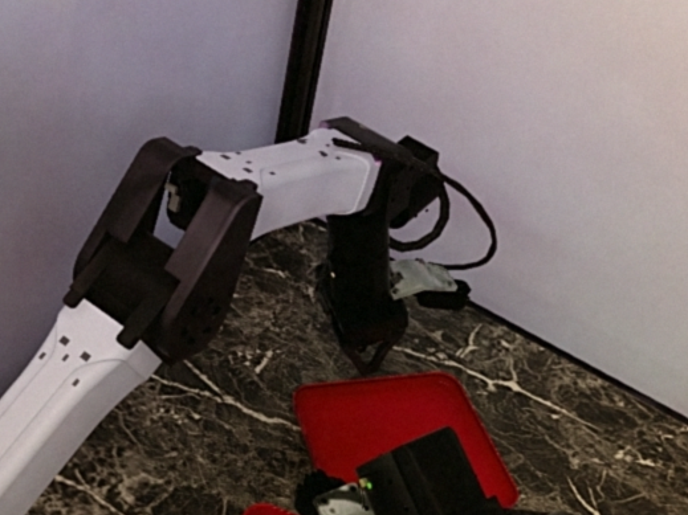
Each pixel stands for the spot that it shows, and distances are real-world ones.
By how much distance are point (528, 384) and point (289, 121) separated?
1.426 feet

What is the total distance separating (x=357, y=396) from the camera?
1081 millimetres

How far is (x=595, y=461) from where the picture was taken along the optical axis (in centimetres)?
107.1

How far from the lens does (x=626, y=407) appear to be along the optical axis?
1.15 m

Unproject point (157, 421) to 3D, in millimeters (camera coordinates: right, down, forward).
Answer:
(-180, 158, 1006)

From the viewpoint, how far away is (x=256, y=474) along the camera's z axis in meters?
0.98

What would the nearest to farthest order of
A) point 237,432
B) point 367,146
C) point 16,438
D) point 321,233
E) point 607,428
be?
point 16,438 < point 367,146 < point 237,432 < point 607,428 < point 321,233

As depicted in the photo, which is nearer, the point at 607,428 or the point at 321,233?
the point at 607,428

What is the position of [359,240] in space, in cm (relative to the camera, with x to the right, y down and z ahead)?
(1.4, -1.5, 92.6)

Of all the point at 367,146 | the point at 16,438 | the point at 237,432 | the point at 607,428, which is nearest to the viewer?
the point at 16,438

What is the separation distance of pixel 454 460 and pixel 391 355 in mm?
526

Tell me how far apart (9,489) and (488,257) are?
0.50 metres

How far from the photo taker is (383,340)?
1.02 meters

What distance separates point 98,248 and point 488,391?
0.55m

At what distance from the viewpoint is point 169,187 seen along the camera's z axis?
2.312ft

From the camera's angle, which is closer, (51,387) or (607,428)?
(51,387)

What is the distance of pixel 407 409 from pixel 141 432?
0.896ft

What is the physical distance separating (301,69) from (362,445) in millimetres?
460

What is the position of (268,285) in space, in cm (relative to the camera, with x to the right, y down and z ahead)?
(-8.7, 3.2, 120.0)

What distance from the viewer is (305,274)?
122.8 centimetres

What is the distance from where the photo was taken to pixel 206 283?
69.0 centimetres

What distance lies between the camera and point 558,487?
103.2 centimetres

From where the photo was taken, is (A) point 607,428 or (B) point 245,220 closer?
(B) point 245,220
